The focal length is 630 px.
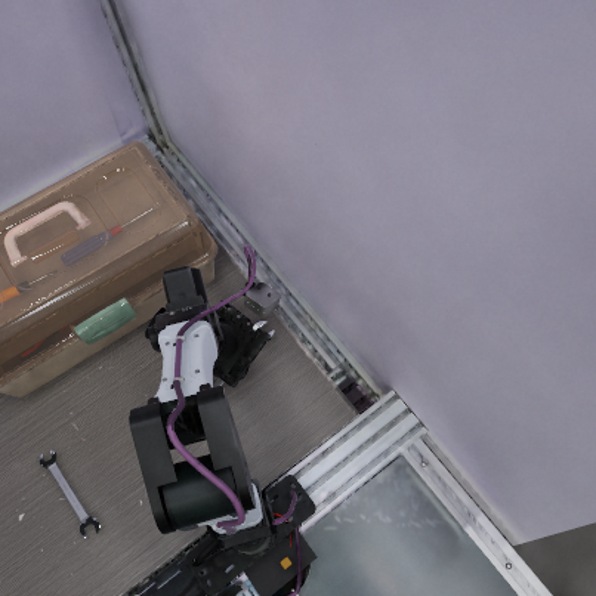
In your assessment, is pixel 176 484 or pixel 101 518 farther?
pixel 101 518

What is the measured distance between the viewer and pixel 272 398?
3.443 ft

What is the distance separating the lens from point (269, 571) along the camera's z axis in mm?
937

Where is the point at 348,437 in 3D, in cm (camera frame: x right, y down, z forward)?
(8.2, 22.8, 102.4)

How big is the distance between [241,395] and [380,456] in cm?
25.0

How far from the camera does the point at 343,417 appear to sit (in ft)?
3.38

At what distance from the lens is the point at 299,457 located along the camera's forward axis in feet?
3.30

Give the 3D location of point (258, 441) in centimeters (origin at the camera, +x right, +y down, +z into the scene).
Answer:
(-6.4, 23.3, 102.0)

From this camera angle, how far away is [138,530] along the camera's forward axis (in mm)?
972

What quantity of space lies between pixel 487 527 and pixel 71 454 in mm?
668

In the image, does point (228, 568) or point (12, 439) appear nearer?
point (228, 568)

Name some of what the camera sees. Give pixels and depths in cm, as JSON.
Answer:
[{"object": "brown toolbox", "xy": [120, 215], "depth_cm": 97.7}, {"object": "small silver wrench", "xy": [73, 500], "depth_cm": 99.2}]

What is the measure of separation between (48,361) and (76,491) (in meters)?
0.21

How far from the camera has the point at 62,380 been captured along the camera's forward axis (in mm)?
1084

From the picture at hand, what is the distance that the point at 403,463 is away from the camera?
3.272 feet

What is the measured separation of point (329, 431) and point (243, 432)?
140mm

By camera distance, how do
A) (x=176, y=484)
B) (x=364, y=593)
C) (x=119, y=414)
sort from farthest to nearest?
(x=119, y=414)
(x=364, y=593)
(x=176, y=484)

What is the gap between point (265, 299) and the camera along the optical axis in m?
0.95
